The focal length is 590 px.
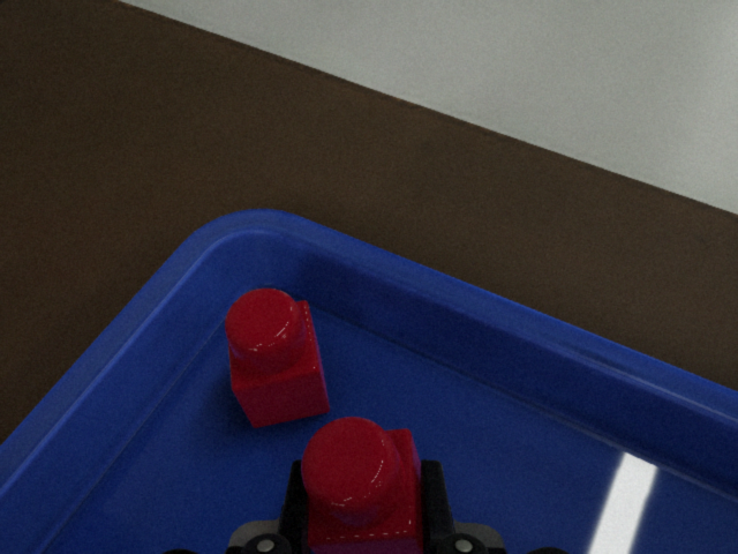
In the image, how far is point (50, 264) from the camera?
297mm

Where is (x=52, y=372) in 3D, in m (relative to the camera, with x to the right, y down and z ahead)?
(-0.140, 0.042, 0.262)

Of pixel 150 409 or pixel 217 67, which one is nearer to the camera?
pixel 150 409

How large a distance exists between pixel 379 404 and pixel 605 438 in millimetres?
89

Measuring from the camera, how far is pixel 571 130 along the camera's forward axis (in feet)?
1.11

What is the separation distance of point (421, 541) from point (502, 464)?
68 millimetres

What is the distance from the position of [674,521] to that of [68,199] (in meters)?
0.32

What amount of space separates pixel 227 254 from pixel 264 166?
8.3 centimetres

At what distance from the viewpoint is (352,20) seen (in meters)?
0.41

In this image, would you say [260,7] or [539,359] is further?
[260,7]

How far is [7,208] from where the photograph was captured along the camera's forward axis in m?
0.32

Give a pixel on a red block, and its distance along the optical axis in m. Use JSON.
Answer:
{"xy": [268, 334], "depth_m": 0.197}

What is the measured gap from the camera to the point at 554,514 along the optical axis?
0.705 feet

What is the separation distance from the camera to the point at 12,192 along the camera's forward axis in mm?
328

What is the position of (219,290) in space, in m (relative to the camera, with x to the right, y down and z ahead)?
(-0.067, 0.006, 0.265)

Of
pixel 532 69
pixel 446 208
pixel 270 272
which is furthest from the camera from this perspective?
pixel 532 69

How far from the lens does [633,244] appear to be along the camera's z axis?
11.26 inches

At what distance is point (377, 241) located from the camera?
0.29 metres
